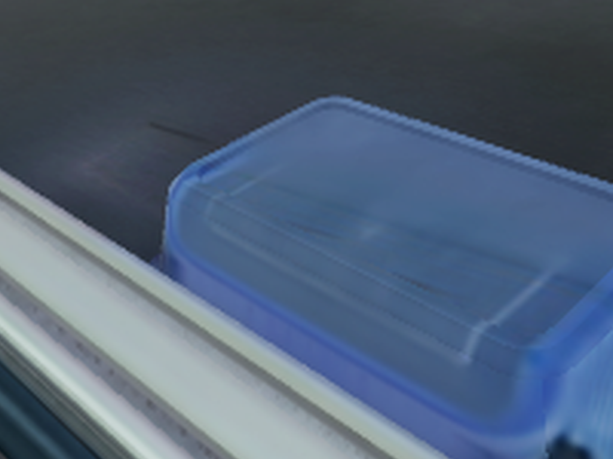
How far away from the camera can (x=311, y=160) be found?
26.0 cm

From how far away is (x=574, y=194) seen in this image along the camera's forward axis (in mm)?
223

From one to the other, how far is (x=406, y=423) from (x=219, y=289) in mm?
73

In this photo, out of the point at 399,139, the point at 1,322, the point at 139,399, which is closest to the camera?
the point at 139,399

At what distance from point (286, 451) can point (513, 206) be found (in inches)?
3.63

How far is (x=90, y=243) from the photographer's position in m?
0.247

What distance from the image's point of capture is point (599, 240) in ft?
0.672

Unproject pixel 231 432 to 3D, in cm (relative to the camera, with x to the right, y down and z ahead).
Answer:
(-1.4, 4.1, 17.9)

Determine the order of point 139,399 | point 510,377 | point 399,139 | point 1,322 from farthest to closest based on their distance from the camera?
point 399,139 → point 1,322 → point 139,399 → point 510,377

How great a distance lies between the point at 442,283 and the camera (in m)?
0.201

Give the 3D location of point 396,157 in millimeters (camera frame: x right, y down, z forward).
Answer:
(28, -22, 254)

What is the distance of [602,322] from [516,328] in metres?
0.019

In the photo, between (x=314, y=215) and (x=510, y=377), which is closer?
(x=510, y=377)

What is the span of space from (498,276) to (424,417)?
3.7cm

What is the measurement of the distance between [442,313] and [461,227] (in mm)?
36

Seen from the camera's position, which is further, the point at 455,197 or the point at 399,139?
the point at 399,139

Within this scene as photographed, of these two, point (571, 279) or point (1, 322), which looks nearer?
point (571, 279)

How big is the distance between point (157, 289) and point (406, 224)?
66 millimetres

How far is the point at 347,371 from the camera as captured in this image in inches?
8.40

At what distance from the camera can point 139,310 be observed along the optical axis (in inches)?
8.57

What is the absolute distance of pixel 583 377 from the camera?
0.176 meters

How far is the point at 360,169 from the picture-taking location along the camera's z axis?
25.1 centimetres

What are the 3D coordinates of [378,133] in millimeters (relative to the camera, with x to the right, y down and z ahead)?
(24, -31, 268)
